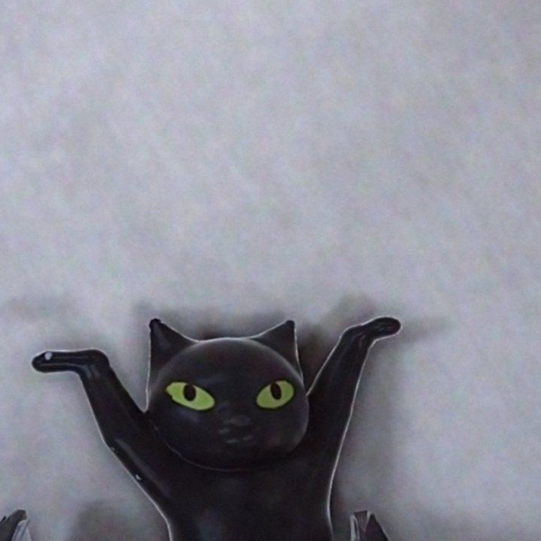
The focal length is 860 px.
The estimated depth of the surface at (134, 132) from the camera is 110 mm.
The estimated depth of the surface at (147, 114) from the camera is 109 mm.
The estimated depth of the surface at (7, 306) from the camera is 111 mm.
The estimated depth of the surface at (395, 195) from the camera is 109 mm.
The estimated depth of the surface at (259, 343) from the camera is 102 mm.
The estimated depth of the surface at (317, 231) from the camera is 110 mm.
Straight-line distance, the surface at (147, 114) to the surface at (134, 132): 3 mm.
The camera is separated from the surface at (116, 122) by 110 mm.
